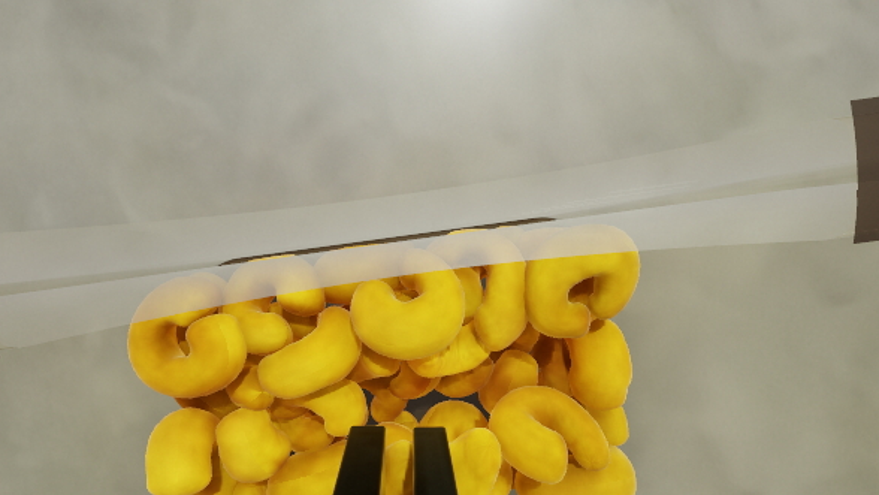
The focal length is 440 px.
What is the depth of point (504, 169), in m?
0.162
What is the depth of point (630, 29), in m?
0.158
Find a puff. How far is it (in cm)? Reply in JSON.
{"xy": [532, 437], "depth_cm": 11.5}
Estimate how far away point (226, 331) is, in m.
0.114
